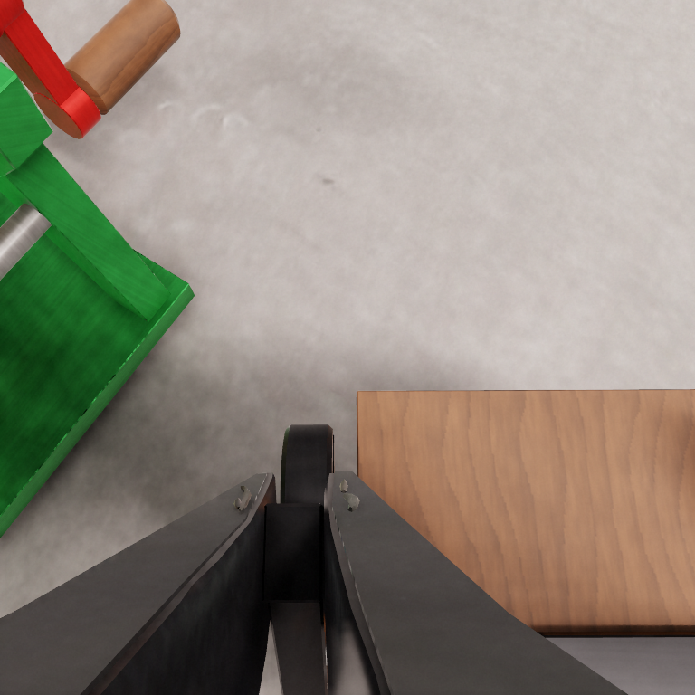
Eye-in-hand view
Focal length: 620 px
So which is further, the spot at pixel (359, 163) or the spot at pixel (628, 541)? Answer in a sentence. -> Comparing how far the spot at pixel (359, 163) and the spot at pixel (628, 541) are from the camera, the farther is the spot at pixel (359, 163).
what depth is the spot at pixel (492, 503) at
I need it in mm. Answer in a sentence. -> Looking through the camera, the spot at pixel (492, 503) is about 104 millimeters away.
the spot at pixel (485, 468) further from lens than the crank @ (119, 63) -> no
